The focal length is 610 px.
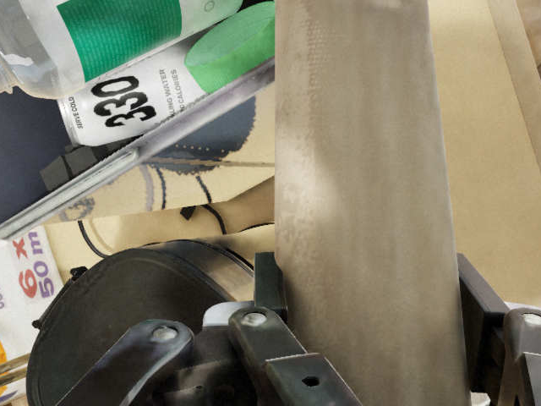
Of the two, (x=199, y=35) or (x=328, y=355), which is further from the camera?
(x=199, y=35)

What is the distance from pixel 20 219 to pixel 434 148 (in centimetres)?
26.2

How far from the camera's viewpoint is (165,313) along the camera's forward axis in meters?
0.35

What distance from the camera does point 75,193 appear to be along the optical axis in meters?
0.33

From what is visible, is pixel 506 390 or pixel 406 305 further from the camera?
pixel 406 305

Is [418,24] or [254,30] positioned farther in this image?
[254,30]

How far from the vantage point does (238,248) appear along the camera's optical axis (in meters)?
0.44

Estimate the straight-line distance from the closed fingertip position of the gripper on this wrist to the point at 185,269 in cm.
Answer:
18.8

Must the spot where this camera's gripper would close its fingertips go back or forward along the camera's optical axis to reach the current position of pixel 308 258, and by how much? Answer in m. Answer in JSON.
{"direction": "back", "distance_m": 0.029}

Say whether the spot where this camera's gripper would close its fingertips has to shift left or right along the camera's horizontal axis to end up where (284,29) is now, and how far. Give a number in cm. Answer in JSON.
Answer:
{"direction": "left", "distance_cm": 2.1}

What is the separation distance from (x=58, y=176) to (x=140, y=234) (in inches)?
13.28

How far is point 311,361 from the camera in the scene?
0.10m

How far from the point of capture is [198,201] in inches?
23.29

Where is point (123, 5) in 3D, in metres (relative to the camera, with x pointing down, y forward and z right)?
(-0.095, 0.290, -0.071)

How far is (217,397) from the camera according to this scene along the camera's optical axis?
0.13 metres

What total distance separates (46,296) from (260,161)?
13.37 inches

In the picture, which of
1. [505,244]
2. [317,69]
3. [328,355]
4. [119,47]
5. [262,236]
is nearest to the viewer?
[328,355]

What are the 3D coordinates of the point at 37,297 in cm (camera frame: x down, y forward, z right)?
(11.0, 70.1, -27.2)

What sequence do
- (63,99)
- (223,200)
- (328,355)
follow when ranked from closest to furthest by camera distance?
(328,355), (63,99), (223,200)

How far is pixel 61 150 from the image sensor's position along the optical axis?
1.483ft

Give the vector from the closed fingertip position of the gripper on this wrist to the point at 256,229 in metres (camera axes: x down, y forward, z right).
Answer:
(0.002, 0.389, -0.038)

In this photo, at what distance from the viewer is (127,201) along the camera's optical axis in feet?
1.44

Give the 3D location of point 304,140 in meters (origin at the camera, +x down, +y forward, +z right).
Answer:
(-0.016, 0.159, 0.009)

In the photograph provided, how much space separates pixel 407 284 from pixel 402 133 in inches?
1.53

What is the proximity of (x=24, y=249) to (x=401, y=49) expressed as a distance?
64.6cm

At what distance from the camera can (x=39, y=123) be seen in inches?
17.45

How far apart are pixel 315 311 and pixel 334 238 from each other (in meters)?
0.02
